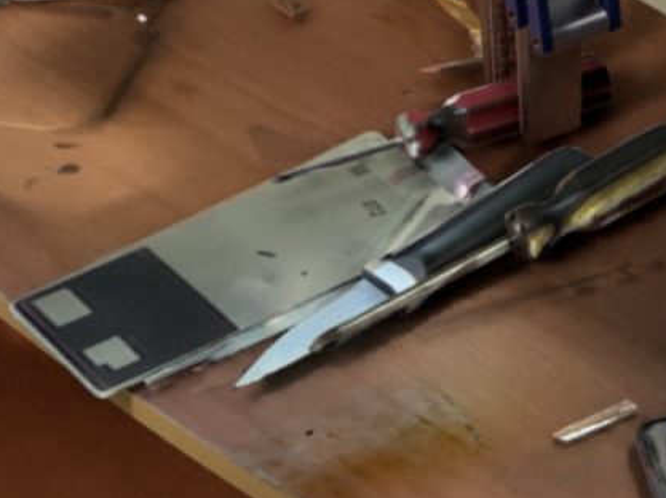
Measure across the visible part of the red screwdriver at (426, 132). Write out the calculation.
Physical size ≈ 9.6 cm
Edges: (271, 181), (518, 104)
Apparent size = √((518 − 271)² + (181 − 104)²) = 259 px
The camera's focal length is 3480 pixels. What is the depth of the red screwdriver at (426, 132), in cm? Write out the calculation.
Distance from the camera = focal length × physical size ÷ apparent size = 3480 × 9.6 ÷ 259 = 129.0 cm
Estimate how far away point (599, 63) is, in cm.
128.4
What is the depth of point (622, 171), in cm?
122.8
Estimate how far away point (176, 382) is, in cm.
119.2
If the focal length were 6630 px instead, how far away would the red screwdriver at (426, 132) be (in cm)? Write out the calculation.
Distance from the camera = focal length × physical size ÷ apparent size = 6630 × 9.6 ÷ 259 = 245.7 cm
